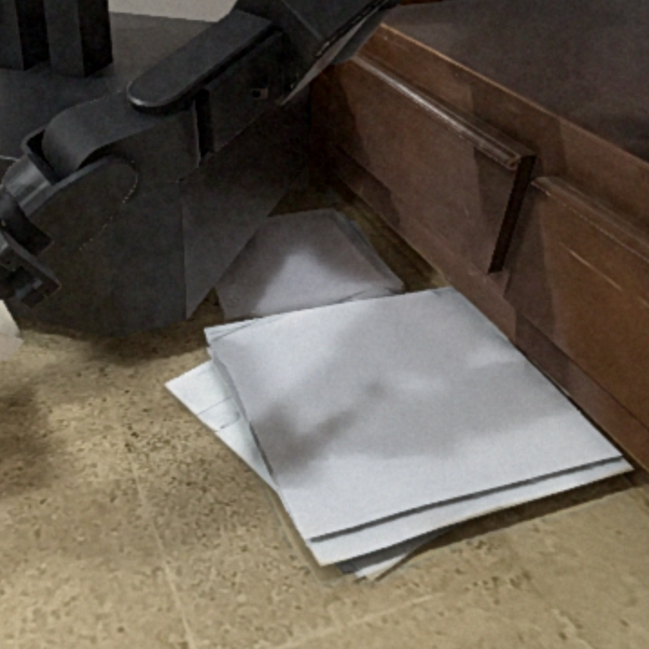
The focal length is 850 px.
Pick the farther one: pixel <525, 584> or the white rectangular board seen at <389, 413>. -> Looking at pixel <525, 584> and the white rectangular board seen at <389, 413>, the one further back is the white rectangular board seen at <389, 413>.
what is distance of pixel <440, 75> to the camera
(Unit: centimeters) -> From where the picture was taken, pixel <440, 75> is about 107.2 centimetres away.
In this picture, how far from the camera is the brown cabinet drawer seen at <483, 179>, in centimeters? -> The image puts the brown cabinet drawer seen at <483, 179> at a depth of 97.8 centimetres.
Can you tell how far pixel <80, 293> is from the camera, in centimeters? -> From where the picture was taken, pixel <80, 293> is about 95.0 centimetres away.
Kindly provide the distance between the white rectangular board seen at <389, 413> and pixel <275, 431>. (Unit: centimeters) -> The 3D distance between the white rectangular board seen at <389, 413> and pixel <275, 431> comes to 12.1 centimetres.
